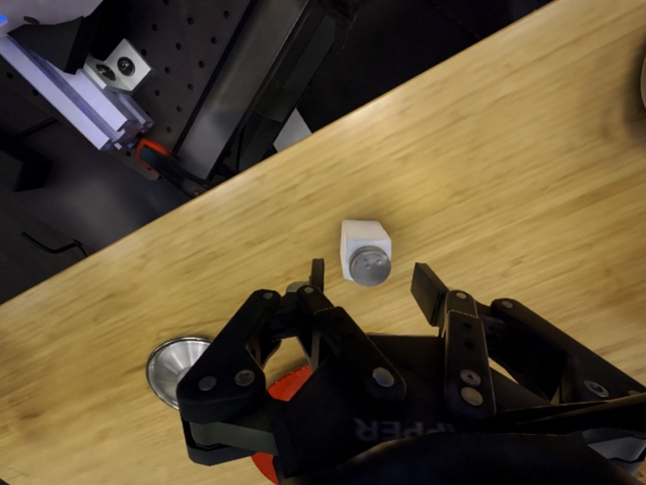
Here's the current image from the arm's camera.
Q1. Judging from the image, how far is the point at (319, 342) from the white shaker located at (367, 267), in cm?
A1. 9.3cm.

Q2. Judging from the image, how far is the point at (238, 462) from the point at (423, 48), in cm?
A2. 117.8cm.

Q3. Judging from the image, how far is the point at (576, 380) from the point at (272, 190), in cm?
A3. 21.7cm.

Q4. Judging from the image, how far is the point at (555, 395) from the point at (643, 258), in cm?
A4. 29.2cm.

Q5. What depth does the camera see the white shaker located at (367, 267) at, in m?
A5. 0.187m.

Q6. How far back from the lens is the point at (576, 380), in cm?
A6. 8.1cm.

